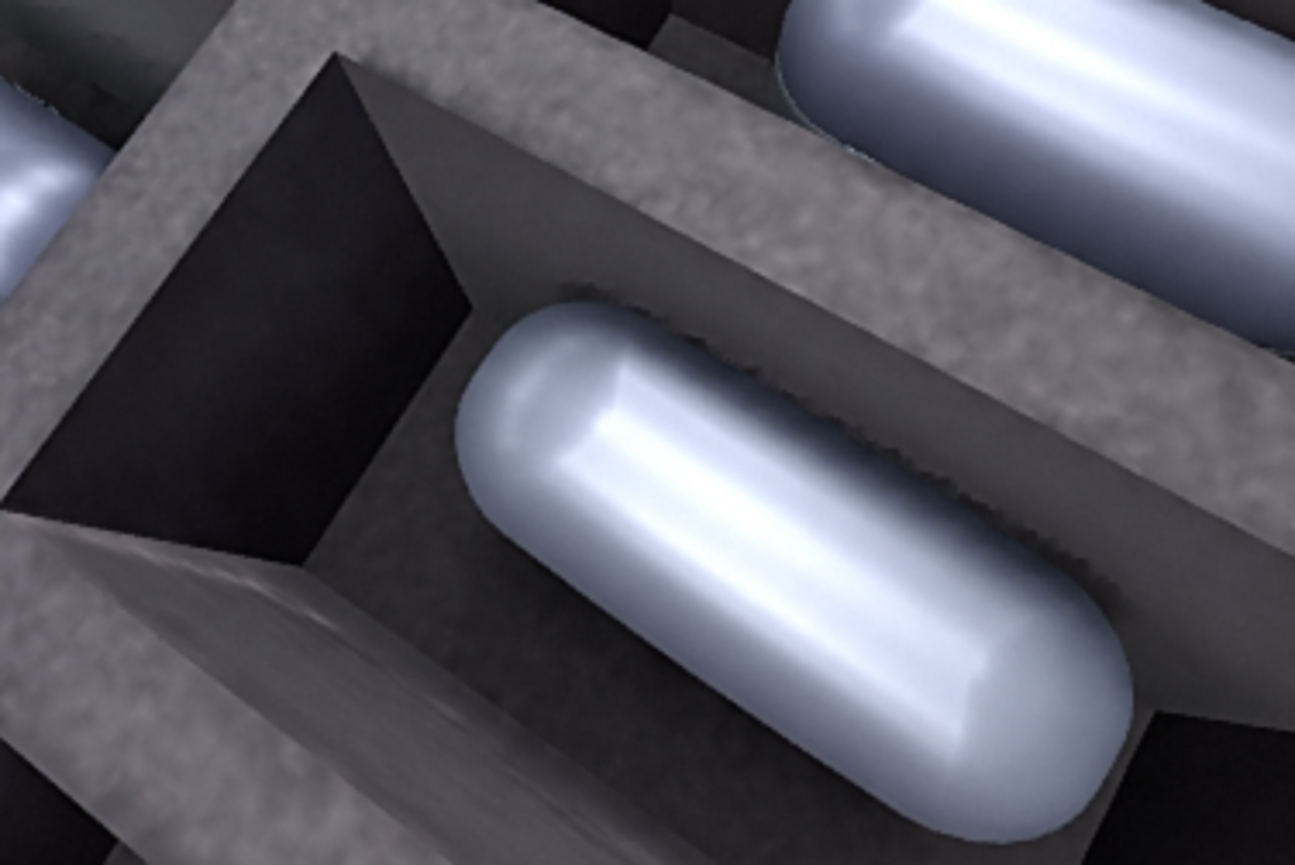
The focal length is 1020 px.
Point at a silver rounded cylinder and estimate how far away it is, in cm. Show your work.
Position in the image: (811, 573)
Edges: (485, 362), (1104, 774)
Apparent span = √((1104 − 485)² + (774 − 362)²) = 744 px
True span ≈ 5.4 cm
Distance from the camera = focal length × true span ÷ apparent span = 1020 × 5.4 ÷ 744 = 7.4 cm
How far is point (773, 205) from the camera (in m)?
0.07
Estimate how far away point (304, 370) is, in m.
0.10
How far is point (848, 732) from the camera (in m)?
0.07
